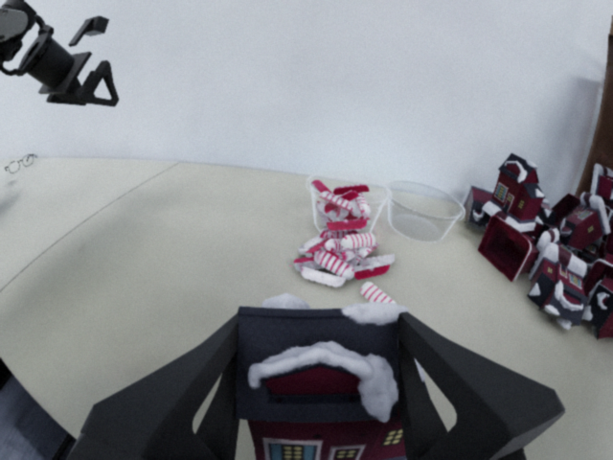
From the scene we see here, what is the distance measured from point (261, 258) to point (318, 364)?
265 mm

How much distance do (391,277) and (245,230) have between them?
0.217 metres

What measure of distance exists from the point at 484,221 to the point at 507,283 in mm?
147

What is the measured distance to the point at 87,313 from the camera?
0.714 ft

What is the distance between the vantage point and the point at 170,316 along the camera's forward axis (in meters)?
0.241

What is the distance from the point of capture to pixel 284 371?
0.082m

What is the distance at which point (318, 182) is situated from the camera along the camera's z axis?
0.377m

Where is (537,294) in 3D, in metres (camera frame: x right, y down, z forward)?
(0.330, 0.092, 0.274)

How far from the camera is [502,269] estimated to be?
34.7 centimetres

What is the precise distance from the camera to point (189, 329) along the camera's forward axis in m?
0.232

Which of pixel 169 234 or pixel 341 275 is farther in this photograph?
pixel 169 234

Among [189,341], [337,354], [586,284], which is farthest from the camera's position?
[586,284]

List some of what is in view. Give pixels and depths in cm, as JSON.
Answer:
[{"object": "dark red house", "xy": [566, 286], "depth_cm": 23.5}, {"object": "striped half-cylinder", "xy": [338, 264], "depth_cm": 30.8}, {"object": "clear plastic bowl", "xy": [411, 201], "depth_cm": 48.2}, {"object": "toy house", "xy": [578, 235], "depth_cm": 30.2}]

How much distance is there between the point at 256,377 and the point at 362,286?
231 mm

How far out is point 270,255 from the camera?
1.134 ft

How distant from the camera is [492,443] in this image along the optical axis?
32 mm

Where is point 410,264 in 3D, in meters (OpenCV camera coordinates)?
(0.144, 0.049, 0.351)

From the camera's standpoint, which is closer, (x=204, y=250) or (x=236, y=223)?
(x=204, y=250)
